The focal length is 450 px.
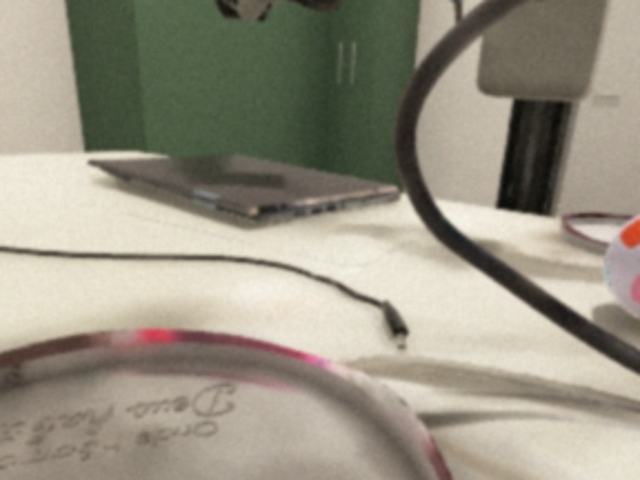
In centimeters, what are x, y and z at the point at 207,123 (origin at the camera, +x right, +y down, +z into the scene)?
(-42.0, -45.4, 194.7)

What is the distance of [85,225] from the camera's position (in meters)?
0.41

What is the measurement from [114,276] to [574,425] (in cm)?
26.2

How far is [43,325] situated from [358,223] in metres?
0.29

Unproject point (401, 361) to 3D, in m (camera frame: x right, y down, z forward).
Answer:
(0.039, 0.056, 0.196)

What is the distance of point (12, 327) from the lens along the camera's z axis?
0.23 meters

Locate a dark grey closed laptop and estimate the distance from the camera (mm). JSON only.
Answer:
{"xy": [270, 198], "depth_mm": 449}

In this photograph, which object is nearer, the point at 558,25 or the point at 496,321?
the point at 496,321

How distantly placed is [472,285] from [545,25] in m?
0.52

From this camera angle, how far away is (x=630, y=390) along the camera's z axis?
0.17m

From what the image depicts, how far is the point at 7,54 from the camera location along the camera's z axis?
1744 millimetres

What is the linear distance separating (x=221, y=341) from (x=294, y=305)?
0.239 ft

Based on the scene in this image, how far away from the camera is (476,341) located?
0.706ft

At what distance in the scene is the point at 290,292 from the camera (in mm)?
273

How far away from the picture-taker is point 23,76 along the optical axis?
1790mm

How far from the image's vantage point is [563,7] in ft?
2.00

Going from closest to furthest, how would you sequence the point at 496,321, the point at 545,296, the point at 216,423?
the point at 216,423
the point at 545,296
the point at 496,321

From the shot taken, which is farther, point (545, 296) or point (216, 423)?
point (545, 296)

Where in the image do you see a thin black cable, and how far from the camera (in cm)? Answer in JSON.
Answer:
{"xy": [392, 316], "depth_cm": 22.4}
